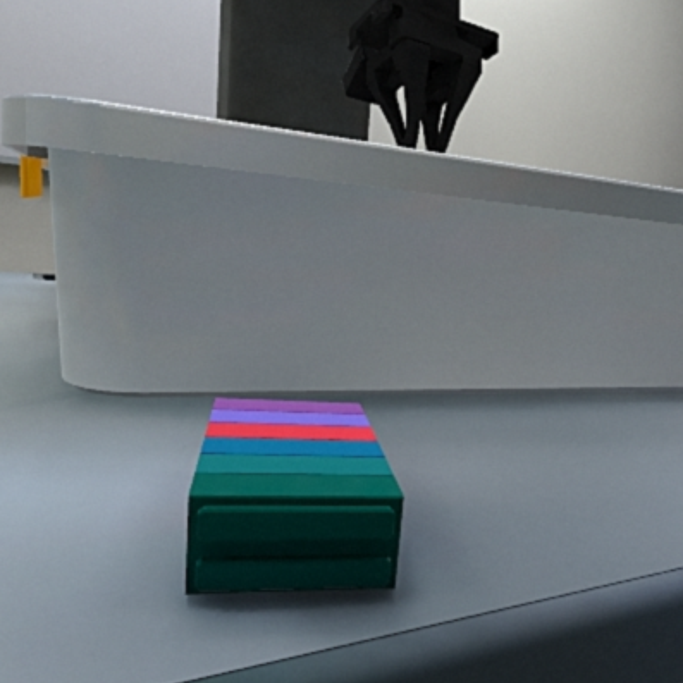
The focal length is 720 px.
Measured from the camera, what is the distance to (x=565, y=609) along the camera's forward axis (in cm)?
11.1

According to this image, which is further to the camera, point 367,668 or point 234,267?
point 234,267

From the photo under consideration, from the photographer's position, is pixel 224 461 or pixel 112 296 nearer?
pixel 224 461

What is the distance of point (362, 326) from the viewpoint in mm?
237

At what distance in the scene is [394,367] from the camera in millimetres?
245

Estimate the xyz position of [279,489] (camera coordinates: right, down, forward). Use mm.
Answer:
(-9, 23, 112)

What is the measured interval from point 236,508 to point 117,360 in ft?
0.402

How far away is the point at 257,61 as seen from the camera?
2.704 ft

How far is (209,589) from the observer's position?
4.27 inches

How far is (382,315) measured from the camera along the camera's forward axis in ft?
0.782

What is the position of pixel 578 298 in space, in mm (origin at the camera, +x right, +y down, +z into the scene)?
(89, -16, 260)

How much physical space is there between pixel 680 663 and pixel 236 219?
16.2 cm

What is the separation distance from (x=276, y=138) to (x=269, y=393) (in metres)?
0.078

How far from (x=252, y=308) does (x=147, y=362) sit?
0.110 ft

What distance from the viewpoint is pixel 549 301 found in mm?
257

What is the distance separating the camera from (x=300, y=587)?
11.0 cm

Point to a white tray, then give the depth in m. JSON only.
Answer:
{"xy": [252, 291], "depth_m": 0.224}

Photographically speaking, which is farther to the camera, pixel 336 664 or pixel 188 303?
pixel 188 303
